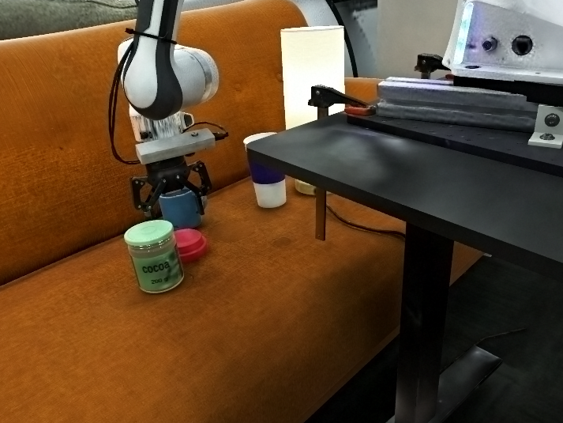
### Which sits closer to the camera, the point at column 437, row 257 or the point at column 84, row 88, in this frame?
The point at column 437, row 257

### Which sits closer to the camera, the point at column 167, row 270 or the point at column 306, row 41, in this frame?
The point at column 167, row 270

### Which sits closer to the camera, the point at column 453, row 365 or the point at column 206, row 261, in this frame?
The point at column 206, row 261

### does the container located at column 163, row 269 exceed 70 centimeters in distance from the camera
Yes

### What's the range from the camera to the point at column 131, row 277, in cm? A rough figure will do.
100 centimeters

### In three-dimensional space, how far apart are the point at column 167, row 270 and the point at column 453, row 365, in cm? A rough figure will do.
74 centimeters

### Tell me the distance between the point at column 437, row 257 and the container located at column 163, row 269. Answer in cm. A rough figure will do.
47 centimeters

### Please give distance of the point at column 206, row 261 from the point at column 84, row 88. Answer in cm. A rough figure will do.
47 centimeters

